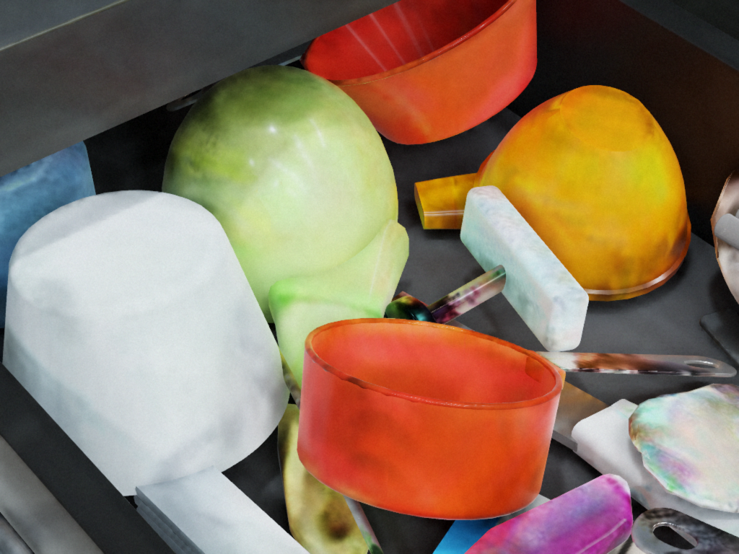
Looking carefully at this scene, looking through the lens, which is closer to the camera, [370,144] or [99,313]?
[99,313]

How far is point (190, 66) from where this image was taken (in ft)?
1.592

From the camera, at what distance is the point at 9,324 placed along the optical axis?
1.594ft

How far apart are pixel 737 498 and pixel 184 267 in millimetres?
167

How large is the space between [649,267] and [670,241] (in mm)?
11

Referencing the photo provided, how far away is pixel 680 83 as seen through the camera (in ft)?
1.863

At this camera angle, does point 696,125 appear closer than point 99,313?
No

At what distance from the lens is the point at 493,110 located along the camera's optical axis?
58.1 centimetres

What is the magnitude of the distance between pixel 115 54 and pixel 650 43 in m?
0.199

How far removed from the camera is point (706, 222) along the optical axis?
589 mm

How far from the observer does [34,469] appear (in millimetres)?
418

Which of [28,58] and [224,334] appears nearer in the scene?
[28,58]

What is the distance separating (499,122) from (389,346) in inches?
6.40

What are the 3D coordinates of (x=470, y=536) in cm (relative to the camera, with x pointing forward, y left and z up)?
(46.9, -2.8, -7.3)

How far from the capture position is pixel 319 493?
0.495 metres

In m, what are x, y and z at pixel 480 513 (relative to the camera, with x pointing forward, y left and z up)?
(0.458, -0.030, -0.065)

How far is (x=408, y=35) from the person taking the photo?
632mm
